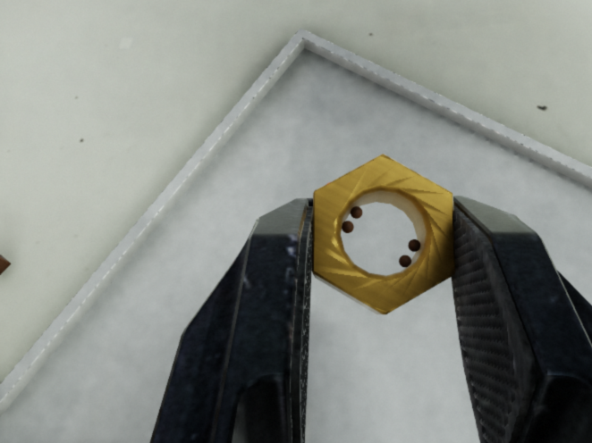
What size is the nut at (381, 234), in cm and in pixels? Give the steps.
Physical size ≈ 2.9 cm
Opposite edges: (313, 272), (453, 196)
Apparent size = √((453 - 313)² + (272 - 196)²) = 159 px
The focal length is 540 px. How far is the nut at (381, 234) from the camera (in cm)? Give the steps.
Distance from the camera = focal length × physical size / apparent size = 540 × 2.9 / 159 = 9.8 cm
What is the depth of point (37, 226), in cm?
18.6
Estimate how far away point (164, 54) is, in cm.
21.6
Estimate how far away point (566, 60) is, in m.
0.210
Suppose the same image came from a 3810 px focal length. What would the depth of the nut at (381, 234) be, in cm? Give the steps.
Distance from the camera = focal length × physical size / apparent size = 3810 × 2.9 / 159 = 69.5 cm
